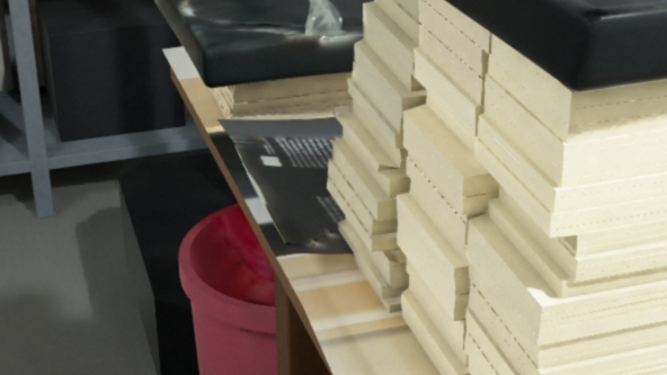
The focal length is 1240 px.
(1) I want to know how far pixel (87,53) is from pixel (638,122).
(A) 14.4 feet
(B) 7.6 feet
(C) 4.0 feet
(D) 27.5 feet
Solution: B
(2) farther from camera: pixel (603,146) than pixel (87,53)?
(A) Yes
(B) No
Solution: B
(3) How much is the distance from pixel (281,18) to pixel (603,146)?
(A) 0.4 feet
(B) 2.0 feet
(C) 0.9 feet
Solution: B
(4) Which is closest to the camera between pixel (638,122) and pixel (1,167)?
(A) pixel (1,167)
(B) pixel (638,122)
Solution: B
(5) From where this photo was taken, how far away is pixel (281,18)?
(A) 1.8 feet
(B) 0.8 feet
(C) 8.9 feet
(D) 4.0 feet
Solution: D
